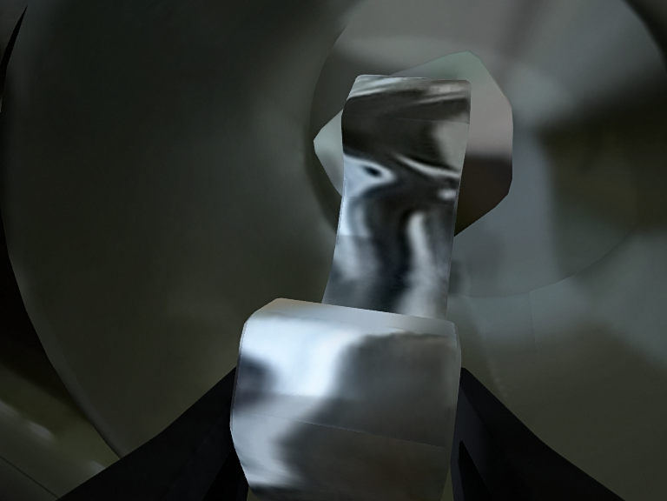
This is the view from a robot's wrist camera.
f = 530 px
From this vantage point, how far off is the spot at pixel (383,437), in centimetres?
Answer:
8.7cm
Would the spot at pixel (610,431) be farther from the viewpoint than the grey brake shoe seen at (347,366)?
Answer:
yes
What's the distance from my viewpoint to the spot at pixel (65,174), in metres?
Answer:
0.134m
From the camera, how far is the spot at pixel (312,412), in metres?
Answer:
0.089m
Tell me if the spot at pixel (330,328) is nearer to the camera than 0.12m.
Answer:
yes
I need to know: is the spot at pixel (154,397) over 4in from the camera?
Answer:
yes
